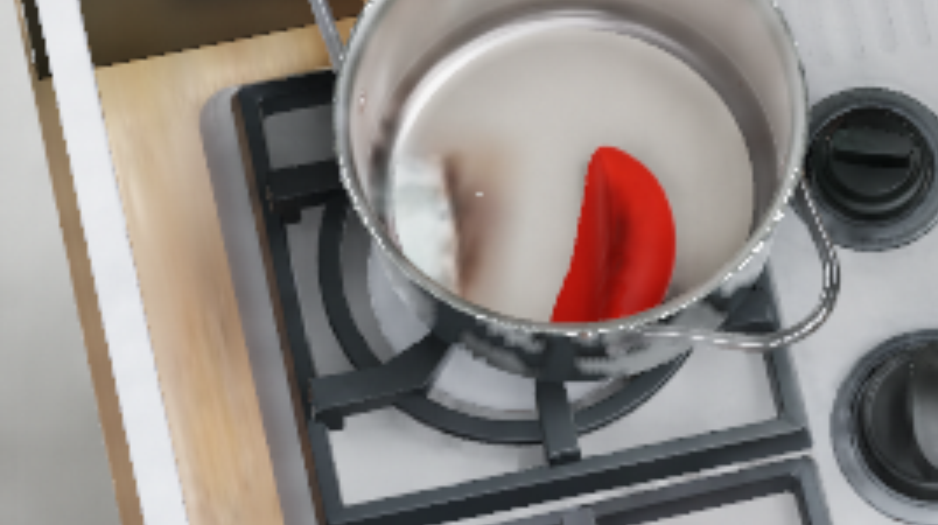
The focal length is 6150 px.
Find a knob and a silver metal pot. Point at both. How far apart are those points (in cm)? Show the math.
Knob: pixel (936, 453), depth ≈ 169.2 cm
Silver metal pot: pixel (449, 92), depth ≈ 172.6 cm
Difference in the image plane ≈ 16.9 cm
Depth difference = 172.6 - 169.2 = 3.4 cm
Total distance = √(difference in the image plane² + depth difference²) = √(16.9² + 3.4²) = 17.2 cm
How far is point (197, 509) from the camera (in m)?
1.714
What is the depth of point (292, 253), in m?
1.730
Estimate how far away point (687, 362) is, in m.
1.723
